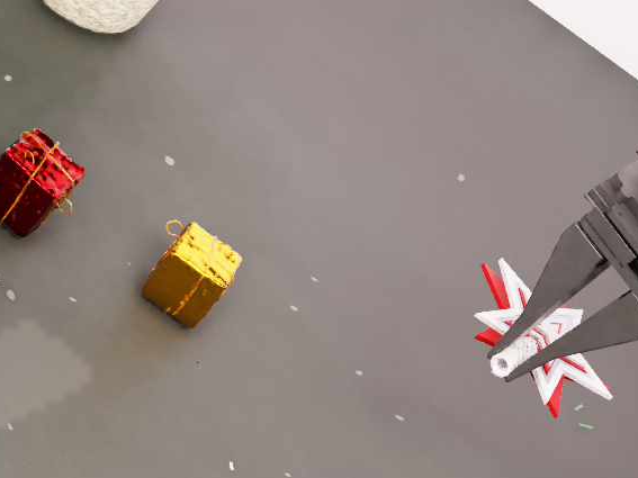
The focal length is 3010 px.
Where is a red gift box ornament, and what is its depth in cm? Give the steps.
Pixel: (39, 168)
Edge pixels: (1, 218), (65, 154)
Span in the image = √((65 − 1)² + (218 − 154)²) = 91 px
True span ≈ 4.5 cm
Depth = focal length × true span / span in the image = 3010 × 4.5 / 91 = 148.8 cm
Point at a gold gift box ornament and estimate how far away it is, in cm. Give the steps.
Pixel: (183, 289)
Edge pixels: (164, 309), (211, 235)
Span in the image = √((211 − 164)² + (309 − 235)²) = 88 px
True span ≈ 4.4 cm
Depth = focal length × true span / span in the image = 3010 × 4.4 / 88 = 150.5 cm
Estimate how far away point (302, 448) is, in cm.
148.6
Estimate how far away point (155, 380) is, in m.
1.46
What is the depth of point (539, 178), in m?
1.78
